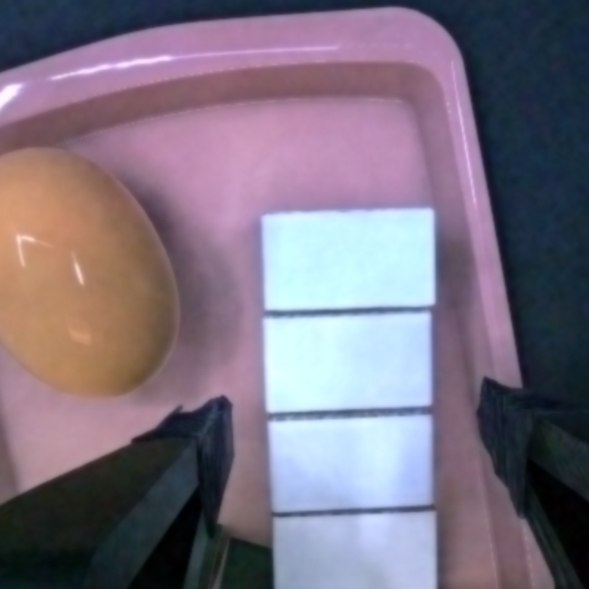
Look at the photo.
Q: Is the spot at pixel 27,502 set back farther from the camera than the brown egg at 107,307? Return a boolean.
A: false
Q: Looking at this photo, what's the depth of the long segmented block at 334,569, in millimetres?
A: around 138 mm
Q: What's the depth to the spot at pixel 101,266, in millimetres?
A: around 128 mm
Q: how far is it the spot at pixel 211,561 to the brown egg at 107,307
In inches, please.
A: around 2.8 in
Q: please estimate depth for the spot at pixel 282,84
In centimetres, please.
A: around 15.7 cm
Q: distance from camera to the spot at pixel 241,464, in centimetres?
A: around 17.3 cm
